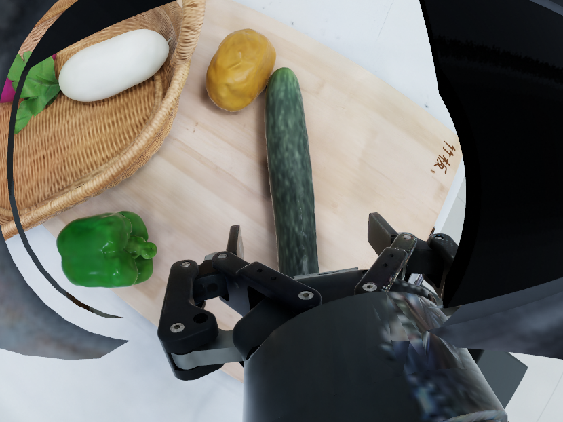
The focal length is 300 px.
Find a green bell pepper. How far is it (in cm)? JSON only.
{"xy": [116, 242], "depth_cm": 22.3}
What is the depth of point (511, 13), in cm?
1.3
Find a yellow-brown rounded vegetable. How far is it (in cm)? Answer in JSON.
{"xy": [235, 57], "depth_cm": 24.4}
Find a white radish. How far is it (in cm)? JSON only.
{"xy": [125, 62], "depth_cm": 25.6}
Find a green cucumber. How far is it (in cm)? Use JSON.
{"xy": [287, 123], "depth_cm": 25.5}
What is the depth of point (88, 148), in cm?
28.0
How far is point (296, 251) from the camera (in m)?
0.239
